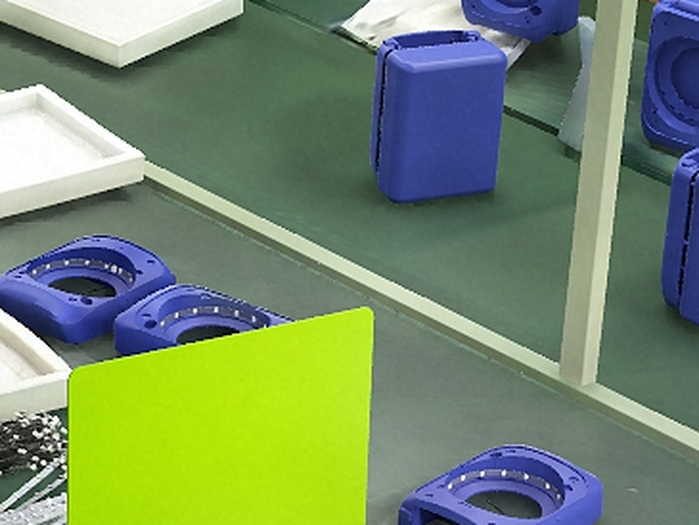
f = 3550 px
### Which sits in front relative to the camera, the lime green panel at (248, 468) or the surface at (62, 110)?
lime green panel at (248, 468)

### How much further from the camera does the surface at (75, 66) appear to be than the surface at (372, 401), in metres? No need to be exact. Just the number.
0.9

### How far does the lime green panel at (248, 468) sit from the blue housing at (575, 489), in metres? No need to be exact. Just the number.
0.5

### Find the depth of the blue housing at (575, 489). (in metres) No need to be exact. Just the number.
4.3

